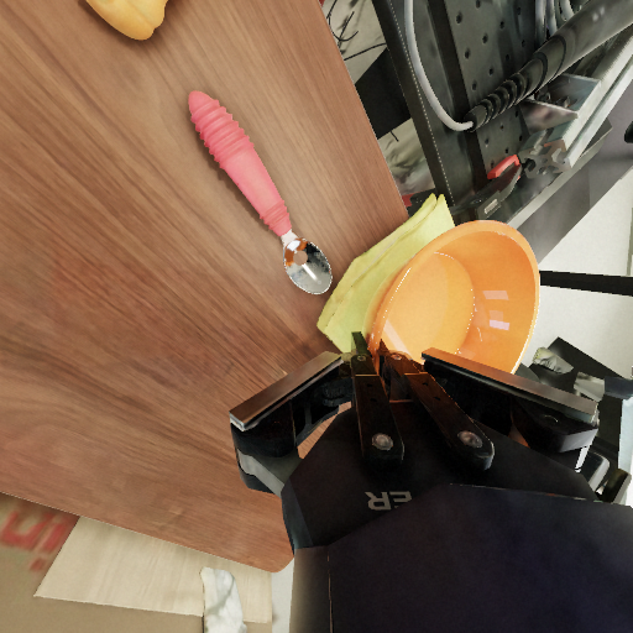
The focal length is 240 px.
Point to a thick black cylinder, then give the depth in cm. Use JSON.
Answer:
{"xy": [577, 42], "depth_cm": 20.2}

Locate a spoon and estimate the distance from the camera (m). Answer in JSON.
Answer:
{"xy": [228, 151], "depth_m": 0.131}

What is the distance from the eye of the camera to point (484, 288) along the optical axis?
20.9cm

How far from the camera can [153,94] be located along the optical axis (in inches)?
4.86

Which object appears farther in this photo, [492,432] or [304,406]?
[304,406]

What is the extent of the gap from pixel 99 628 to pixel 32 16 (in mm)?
337

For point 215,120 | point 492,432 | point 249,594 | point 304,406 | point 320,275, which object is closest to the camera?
point 492,432

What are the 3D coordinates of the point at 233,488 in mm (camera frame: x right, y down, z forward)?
(-74, 153, 209)

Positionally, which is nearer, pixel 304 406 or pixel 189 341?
pixel 304 406

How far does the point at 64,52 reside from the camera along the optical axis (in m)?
0.11

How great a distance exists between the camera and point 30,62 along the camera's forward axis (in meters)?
0.10

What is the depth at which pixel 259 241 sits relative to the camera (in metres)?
0.16

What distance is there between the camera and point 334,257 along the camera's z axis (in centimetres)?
18.9

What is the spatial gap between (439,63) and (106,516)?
464 millimetres

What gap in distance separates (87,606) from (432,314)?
1.050 feet

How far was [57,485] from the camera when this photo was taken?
0.15 metres

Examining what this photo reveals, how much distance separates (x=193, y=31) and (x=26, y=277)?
0.15 metres

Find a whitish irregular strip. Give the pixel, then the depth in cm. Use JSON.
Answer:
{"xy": [216, 585], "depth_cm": 22.0}

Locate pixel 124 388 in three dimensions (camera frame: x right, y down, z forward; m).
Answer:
(-0.126, 0.047, 0.154)

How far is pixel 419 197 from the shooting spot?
33.2cm
